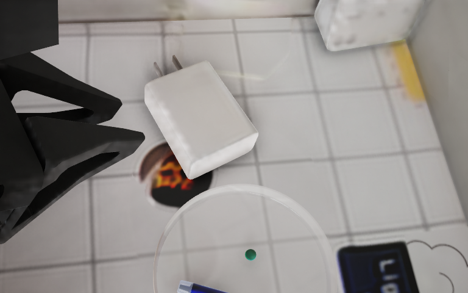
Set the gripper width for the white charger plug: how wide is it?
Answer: 0.046 m
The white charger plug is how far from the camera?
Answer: 0.302 m
